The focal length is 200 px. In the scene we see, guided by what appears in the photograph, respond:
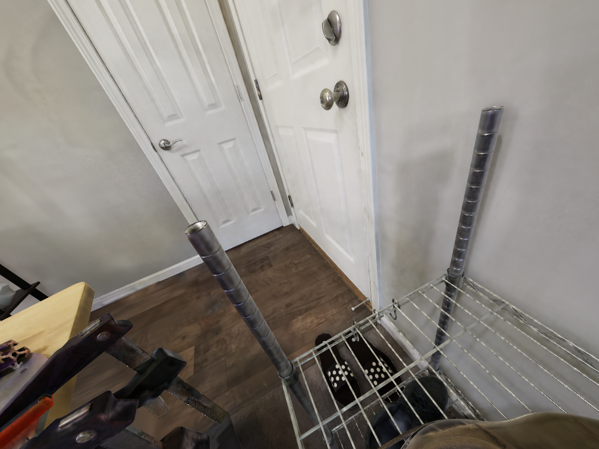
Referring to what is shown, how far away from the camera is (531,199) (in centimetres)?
29.1

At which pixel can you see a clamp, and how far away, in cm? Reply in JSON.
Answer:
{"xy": [0, 432], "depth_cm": 15.8}

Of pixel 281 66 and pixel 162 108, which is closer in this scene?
pixel 281 66

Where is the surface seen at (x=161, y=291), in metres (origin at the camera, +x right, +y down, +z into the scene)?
(-1.038, 0.506, 1.521)

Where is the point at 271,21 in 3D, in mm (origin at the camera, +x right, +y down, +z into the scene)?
(-106, -760, 762)

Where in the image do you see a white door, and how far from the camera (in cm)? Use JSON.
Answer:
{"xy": [169, 43], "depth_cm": 110.4}

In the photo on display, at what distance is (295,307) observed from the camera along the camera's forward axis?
3.703ft

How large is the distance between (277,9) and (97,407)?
103.0cm

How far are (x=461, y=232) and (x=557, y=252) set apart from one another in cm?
10.9

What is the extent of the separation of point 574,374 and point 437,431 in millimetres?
326

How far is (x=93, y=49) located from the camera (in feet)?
3.295

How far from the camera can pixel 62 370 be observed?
181mm

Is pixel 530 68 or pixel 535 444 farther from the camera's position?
pixel 530 68

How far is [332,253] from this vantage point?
1.217m

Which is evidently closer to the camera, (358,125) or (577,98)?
(577,98)

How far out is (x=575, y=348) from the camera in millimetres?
289

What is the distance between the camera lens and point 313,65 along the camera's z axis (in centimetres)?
64.6

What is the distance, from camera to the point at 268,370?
2.951 ft

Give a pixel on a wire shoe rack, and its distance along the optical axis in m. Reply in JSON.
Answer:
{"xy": [470, 209], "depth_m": 0.326}

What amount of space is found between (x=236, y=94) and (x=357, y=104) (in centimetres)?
112.2
